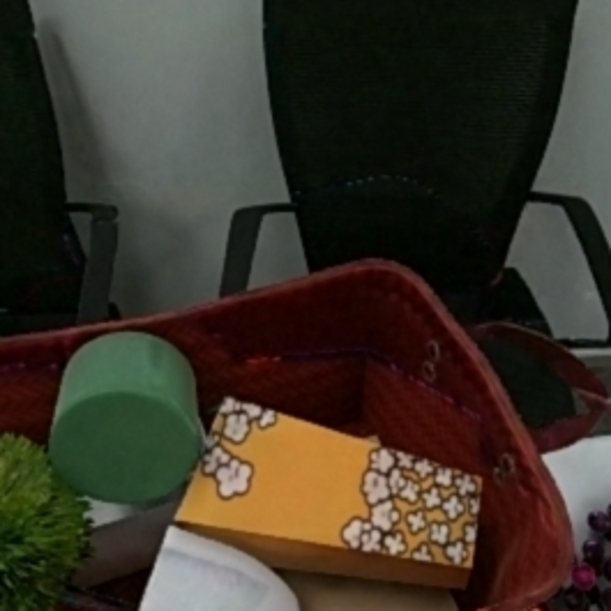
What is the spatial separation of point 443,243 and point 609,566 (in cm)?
68.2

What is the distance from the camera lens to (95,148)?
3.407 ft

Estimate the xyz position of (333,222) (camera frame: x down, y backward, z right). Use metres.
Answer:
(-0.116, -0.906, 0.054)

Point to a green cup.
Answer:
(132,427)

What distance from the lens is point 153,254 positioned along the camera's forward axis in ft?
3.875

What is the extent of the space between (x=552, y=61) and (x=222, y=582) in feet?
2.750

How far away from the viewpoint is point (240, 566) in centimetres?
27.2

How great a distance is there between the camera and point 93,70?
0.958m

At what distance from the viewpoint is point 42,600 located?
27.7cm

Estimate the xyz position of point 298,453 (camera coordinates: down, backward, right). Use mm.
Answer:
(93, -310, -2)

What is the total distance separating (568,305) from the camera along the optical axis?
128.0 centimetres

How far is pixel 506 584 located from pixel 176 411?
208 mm

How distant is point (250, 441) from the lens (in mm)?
319

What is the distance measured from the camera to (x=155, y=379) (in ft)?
1.015

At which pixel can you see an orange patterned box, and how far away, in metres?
(240, 485), 0.301 metres
